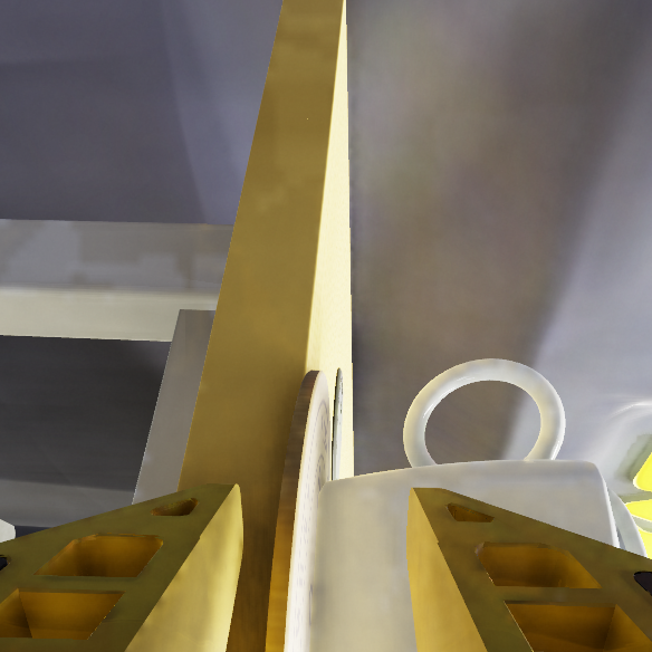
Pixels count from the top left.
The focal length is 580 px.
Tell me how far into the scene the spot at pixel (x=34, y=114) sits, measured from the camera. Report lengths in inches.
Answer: 18.7
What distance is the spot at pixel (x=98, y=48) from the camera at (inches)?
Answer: 17.0
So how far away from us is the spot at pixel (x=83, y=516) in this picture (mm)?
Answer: 1181
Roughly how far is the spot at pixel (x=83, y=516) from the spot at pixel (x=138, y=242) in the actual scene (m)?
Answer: 1.100
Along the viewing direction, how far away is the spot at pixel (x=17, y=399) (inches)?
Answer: 31.3
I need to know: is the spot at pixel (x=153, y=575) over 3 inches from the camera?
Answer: no
